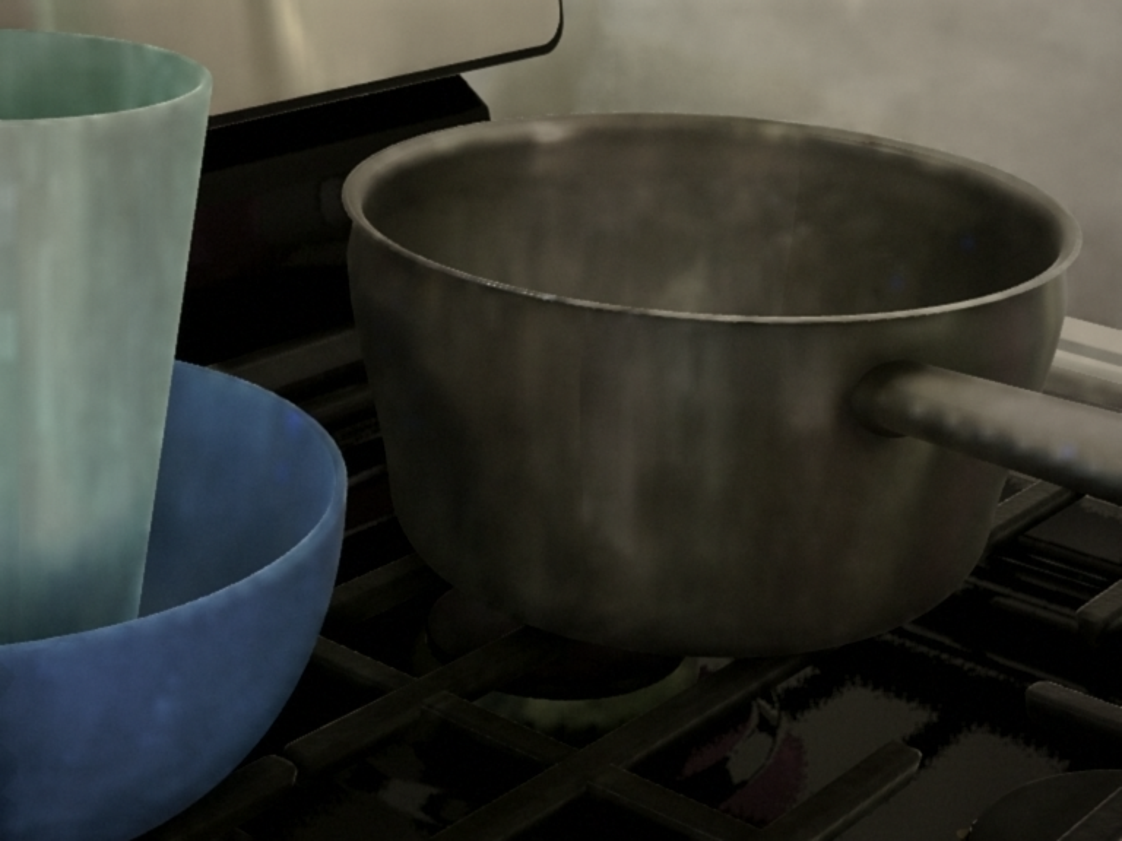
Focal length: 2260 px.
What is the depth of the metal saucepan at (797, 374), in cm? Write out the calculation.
Physical size: about 16.8 cm
Edges: (375, 407), (1054, 354)
Apparent size = sqrt((1054 - 375)^2 + (407 - 354)^2) = 681 px
Distance = focal length * physical size / apparent size = 2260 * 16.8 / 681 = 55.8 cm
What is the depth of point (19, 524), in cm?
44.0
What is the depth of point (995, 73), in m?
0.837
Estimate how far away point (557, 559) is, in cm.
54.9
